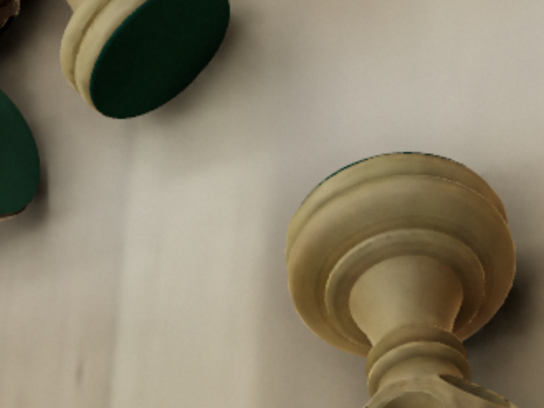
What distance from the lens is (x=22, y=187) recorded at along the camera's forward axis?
0.697 feet

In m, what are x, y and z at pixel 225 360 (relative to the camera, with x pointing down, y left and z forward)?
(0.024, 0.007, 0.194)

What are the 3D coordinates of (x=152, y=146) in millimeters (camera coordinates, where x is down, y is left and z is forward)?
(-10, 20, 211)

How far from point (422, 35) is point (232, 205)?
0.041m

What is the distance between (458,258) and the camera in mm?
157

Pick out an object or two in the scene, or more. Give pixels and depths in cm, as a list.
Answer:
- light pawn (151,43): 19.3 cm

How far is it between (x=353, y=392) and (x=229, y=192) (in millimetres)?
40

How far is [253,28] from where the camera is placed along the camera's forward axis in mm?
207

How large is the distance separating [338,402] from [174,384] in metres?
0.029

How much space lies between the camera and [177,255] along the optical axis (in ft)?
0.665

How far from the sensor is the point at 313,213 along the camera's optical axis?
16.2 centimetres

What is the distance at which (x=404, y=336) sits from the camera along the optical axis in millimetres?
148

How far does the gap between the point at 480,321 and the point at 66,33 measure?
0.250 feet

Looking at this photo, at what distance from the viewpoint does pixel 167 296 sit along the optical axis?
20.2 centimetres

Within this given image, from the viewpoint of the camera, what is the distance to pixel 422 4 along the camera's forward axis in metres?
0.193
